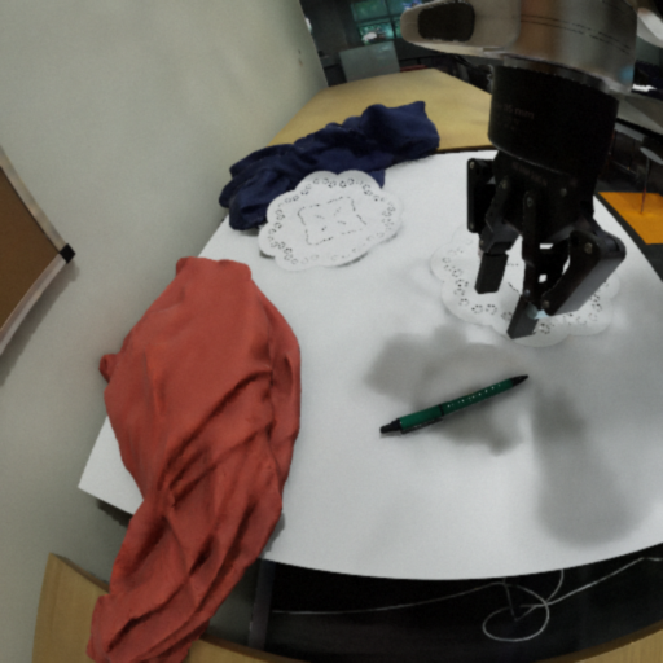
### Farther one, the green pen near 466,400 or the white paper doily near 293,228?
the white paper doily

### Farther one, the spot at pixel 468,92 or the spot at pixel 447,510?
the spot at pixel 468,92

### Farther one, the spot at pixel 389,289 or the spot at pixel 350,557?
the spot at pixel 389,289

### Farther one, the spot at pixel 219,413 or the spot at pixel 483,108?
the spot at pixel 483,108

### distance camera the red cloth near 223,421
Use m.
approx. 0.240 m

